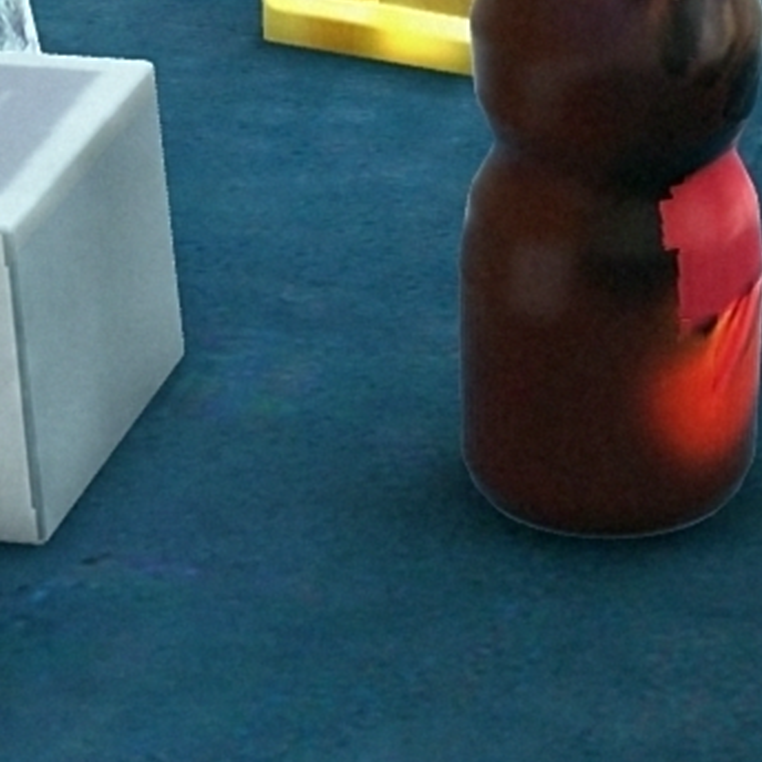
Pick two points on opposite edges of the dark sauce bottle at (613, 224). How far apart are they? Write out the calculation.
True size ≈ 5.2 cm
Edges: (463, 223), (759, 225)
Size in the image = √((759 − 463)² + (225 − 223)²) = 296 px
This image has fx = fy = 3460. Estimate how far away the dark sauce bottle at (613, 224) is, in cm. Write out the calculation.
Distance from the camera = focal length × true size / size in the image = 3460 × 5.2 / 296 = 60.8 cm
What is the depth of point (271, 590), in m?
0.599
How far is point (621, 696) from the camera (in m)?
0.569
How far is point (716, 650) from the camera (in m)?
0.583
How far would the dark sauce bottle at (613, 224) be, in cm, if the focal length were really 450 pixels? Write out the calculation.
Distance from the camera = focal length × true size / size in the image = 450 × 5.2 / 296 = 7.9 cm
